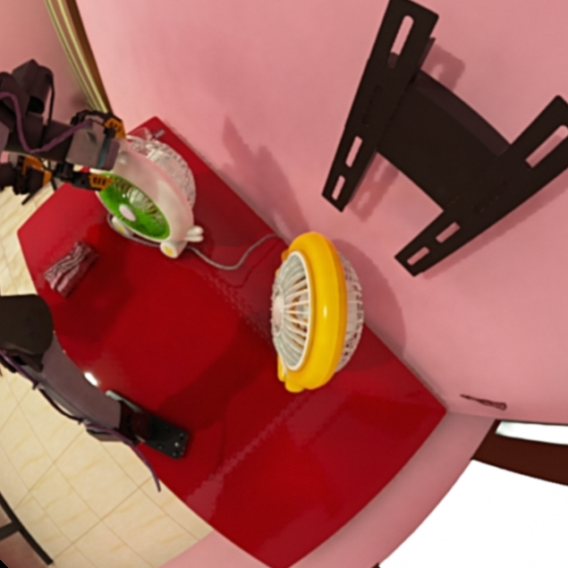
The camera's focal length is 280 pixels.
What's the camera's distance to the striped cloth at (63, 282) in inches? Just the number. 21.8
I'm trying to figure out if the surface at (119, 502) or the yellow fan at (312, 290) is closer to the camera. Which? yellow fan at (312, 290)
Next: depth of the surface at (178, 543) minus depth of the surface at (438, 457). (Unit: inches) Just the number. 18.0
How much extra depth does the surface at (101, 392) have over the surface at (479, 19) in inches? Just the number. 9.9
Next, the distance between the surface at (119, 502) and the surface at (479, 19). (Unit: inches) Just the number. 72.6
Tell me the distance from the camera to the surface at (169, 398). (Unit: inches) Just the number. 20.5
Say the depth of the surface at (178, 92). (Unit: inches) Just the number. 21.3
